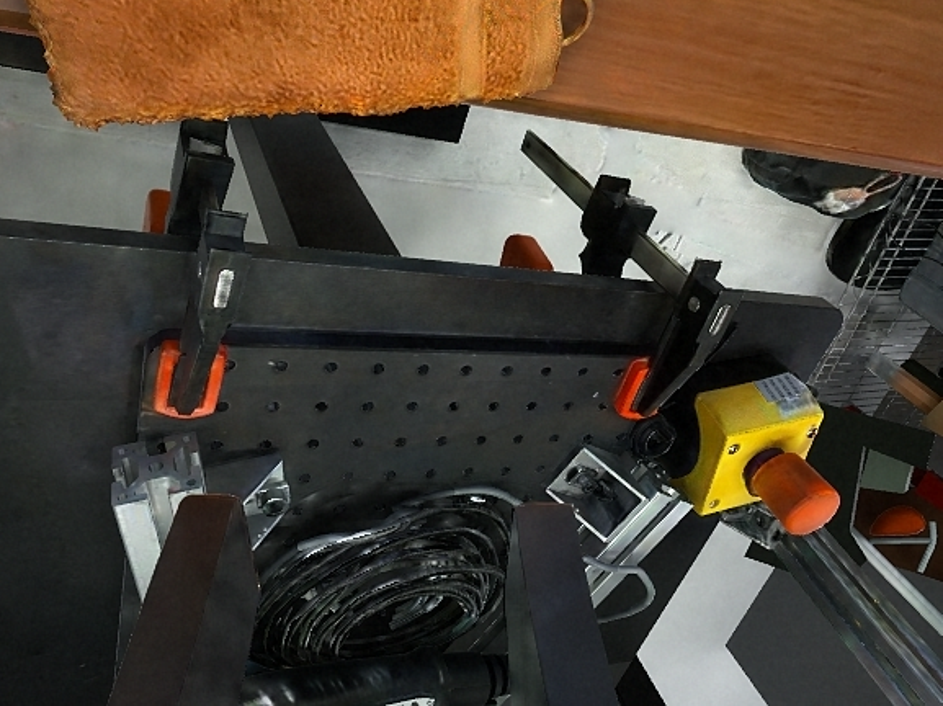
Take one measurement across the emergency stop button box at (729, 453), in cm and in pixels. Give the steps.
Physical span ≈ 9.3 cm
Opposite edges: (663, 466), (813, 437)
Span in pixels = sqrt((813 - 663)^2 + (466 - 437)^2) = 153 px
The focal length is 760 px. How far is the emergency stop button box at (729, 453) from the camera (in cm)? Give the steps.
Distance from the camera = focal length * physical span / span in pixels = 760 * 9.3 / 153 = 46.2 cm
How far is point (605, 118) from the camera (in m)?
0.315
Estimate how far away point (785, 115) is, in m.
0.341
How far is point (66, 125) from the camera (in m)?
0.950
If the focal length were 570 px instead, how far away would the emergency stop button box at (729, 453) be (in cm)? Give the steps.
Distance from the camera = focal length * physical span / span in pixels = 570 * 9.3 / 153 = 34.6 cm
